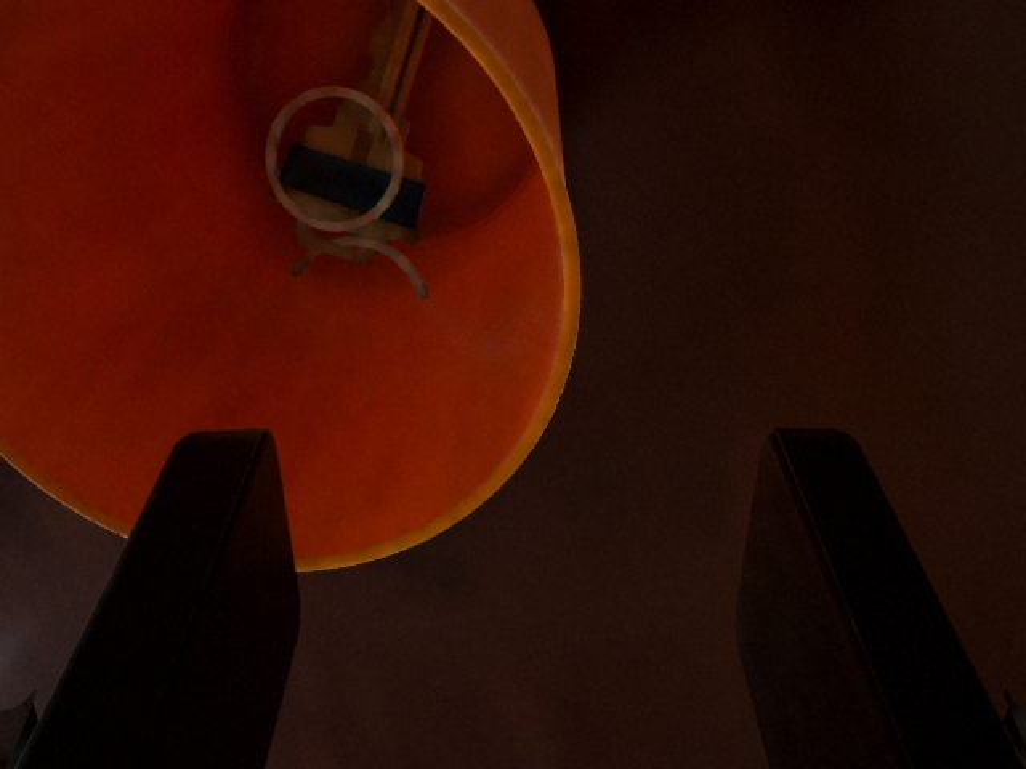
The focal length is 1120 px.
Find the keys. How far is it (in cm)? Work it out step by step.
Pixel: (375, 170)
Endpoints: (266, 147), (403, 149)
Apparent size = √((403 - 266)² + (149 - 147)²) = 137 px
Real size ≈ 2.2 cm
Distance = focal length × real size / apparent size = 1120 × 2.2 / 137 = 18.0 cm
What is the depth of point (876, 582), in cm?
6.6
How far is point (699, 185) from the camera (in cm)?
19.4
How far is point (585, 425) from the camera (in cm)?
22.2
